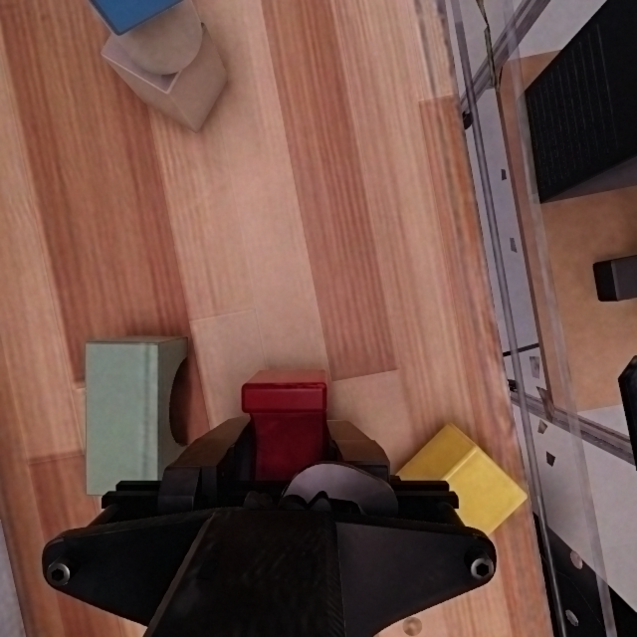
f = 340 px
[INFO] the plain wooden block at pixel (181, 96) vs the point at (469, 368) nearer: plain wooden block at pixel (181, 96)
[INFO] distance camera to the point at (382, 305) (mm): 155
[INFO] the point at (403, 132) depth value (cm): 15.3
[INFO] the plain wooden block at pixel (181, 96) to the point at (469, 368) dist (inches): 6.5
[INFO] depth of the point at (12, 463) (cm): 16.1
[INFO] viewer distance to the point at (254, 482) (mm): 103
